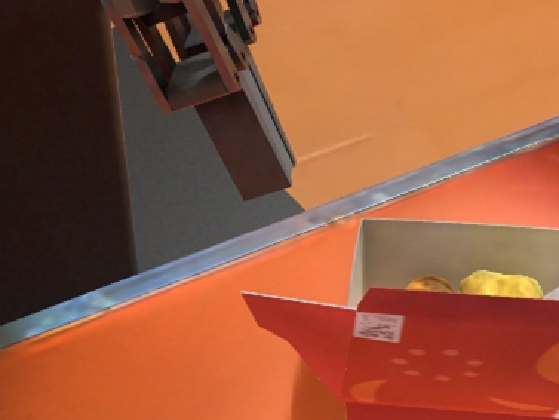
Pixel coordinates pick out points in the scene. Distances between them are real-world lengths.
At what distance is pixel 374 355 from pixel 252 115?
112 millimetres

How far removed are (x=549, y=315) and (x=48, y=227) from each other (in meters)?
0.564

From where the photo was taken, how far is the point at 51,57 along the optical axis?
32.64 inches

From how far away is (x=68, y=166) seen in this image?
90.3 centimetres

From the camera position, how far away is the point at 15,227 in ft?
2.976

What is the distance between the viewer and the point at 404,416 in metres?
0.548

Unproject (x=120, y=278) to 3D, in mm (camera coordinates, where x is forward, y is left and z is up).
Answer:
(1019, 132, -57)

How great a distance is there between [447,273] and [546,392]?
0.482 feet

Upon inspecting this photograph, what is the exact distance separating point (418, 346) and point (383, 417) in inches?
3.76

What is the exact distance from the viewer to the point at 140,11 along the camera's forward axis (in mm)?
465

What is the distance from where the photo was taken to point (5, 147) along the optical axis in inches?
33.59

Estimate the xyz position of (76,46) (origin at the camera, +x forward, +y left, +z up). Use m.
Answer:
(0.837, 0.138, 0.110)

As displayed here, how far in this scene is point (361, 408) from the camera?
0.546 m

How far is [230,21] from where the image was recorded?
0.526 meters

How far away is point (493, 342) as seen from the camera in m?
0.454

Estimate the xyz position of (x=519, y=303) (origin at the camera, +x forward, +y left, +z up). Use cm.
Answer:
(43.4, -8.5, -3.3)
